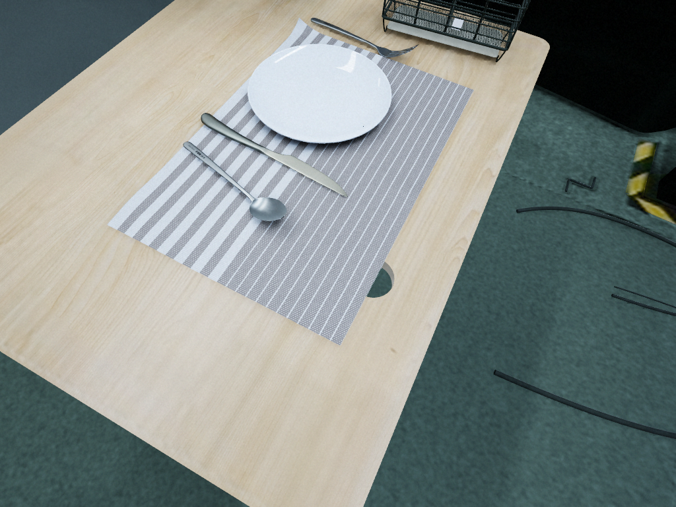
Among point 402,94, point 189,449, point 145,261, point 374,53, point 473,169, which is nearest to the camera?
point 189,449

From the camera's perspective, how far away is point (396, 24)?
2.196ft

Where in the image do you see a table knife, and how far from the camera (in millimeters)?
(210, 119), 556 millimeters

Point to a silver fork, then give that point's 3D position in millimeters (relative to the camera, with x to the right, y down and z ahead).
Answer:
(388, 53), at (80, -317, 654)

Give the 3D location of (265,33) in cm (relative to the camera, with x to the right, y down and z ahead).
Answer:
(-11.7, -35.6, 66.9)

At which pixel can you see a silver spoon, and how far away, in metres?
(272, 214), 0.488 metres

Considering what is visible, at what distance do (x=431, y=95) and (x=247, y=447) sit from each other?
1.723 ft

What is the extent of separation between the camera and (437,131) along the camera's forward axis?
57.9 centimetres

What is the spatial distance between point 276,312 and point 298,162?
0.205 metres

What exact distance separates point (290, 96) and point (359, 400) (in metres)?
0.425

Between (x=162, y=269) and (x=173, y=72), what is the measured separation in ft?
1.084

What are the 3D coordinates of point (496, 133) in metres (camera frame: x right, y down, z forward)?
(0.225, -0.170, 0.586)

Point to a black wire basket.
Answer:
[454,32]

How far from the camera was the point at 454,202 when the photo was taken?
52.2cm

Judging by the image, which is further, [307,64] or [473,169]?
[307,64]

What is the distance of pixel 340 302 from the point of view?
1.463 ft

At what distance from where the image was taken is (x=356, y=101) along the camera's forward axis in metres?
0.594

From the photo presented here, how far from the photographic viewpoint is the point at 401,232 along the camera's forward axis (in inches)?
19.54

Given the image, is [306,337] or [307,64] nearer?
[306,337]

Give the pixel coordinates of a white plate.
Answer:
(325, 101)

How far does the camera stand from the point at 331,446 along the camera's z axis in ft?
1.244

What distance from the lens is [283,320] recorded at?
1.428 ft
